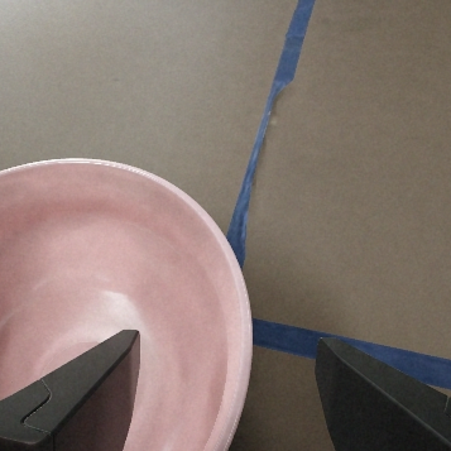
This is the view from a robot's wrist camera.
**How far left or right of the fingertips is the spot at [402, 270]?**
It comes to 70 mm right.

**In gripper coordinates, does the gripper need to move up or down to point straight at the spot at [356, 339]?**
Move the gripper down.

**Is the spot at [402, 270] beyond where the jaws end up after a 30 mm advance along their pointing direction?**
Yes.

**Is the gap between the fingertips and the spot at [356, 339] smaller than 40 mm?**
No.

